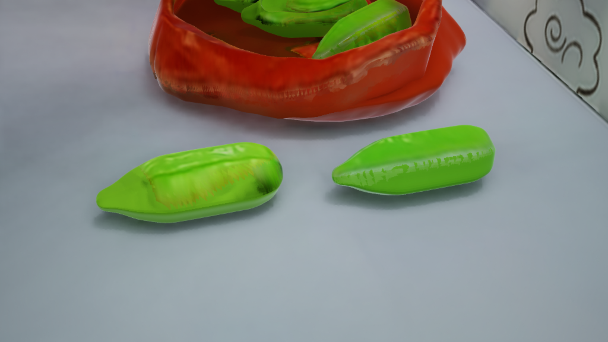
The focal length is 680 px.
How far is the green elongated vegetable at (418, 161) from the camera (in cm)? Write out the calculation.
Physical size ≈ 12.3 cm
Edges: (331, 176), (495, 148)
Size in the image = √((495 - 331)² + (176 - 148)²) = 166 px
Depth = focal length × physical size / size in the image = 680 × 12.3 / 166 = 50.4 cm
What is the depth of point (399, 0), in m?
0.70
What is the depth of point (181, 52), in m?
0.54
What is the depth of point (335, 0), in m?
0.50
